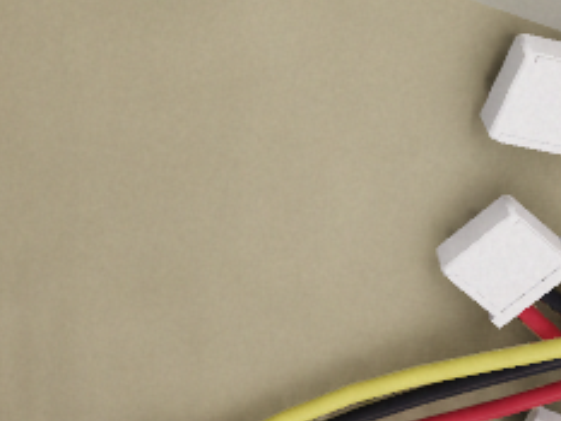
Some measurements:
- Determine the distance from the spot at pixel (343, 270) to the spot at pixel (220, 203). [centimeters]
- 1.0 centimetres.
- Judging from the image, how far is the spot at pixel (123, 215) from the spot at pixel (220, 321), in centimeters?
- 1.1 centimetres.
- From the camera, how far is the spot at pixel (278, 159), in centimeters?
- 11.1 centimetres.
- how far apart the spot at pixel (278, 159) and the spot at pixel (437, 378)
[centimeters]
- 2.0 centimetres.
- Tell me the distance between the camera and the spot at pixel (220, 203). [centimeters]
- 11.2 centimetres.
